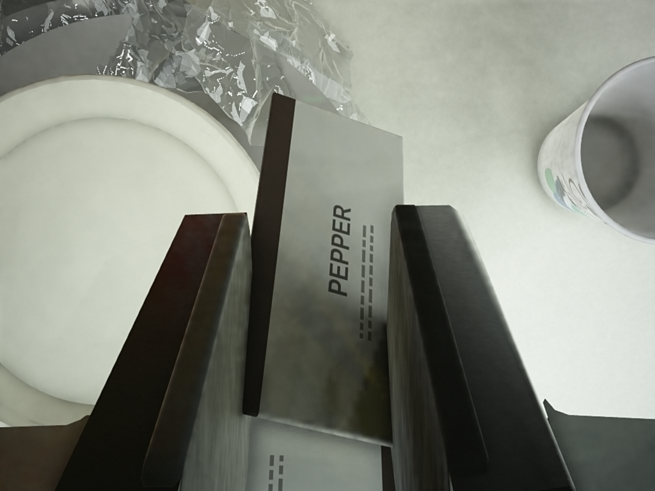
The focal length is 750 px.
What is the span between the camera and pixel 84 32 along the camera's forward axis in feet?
1.20

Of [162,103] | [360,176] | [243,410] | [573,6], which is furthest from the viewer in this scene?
[573,6]

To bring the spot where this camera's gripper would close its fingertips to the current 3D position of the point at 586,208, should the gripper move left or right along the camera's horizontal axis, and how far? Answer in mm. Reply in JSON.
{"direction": "right", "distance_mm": 126}

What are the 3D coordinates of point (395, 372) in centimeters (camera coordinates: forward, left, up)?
(6.4, -0.6, -1.1)

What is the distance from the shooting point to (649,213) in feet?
1.30

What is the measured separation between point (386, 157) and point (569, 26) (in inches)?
15.66

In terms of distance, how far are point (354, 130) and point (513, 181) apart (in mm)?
375

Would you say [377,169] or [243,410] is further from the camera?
[377,169]

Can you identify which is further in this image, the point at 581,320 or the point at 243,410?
the point at 581,320

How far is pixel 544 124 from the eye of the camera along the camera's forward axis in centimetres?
44.5

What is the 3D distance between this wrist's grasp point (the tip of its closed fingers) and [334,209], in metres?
0.01

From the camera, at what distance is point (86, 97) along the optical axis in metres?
0.30

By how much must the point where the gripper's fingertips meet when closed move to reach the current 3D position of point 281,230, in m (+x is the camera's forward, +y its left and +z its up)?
(0.003, 0.004, 0.008)

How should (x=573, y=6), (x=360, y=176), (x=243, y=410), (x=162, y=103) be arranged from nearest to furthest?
1. (x=243, y=410)
2. (x=360, y=176)
3. (x=162, y=103)
4. (x=573, y=6)

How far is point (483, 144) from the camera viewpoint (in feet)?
1.46

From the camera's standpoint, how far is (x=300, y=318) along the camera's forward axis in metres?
0.07

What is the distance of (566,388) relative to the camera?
1.487 feet

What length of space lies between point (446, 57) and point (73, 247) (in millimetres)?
246

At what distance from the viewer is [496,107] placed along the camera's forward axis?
0.45 meters

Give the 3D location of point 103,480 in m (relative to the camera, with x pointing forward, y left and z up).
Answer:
(0.037, 0.011, -0.012)

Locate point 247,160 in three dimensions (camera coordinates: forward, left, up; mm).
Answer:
(295, 31, 34)

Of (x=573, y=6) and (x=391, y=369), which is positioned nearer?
(x=391, y=369)

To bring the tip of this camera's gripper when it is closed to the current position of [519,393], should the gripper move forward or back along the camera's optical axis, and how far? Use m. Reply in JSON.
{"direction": "back", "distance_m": 0.031}

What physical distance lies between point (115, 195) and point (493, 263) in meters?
0.23

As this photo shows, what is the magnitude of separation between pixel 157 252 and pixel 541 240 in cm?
24.1

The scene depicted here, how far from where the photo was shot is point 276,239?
2.94 inches

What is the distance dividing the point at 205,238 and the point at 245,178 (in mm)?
239
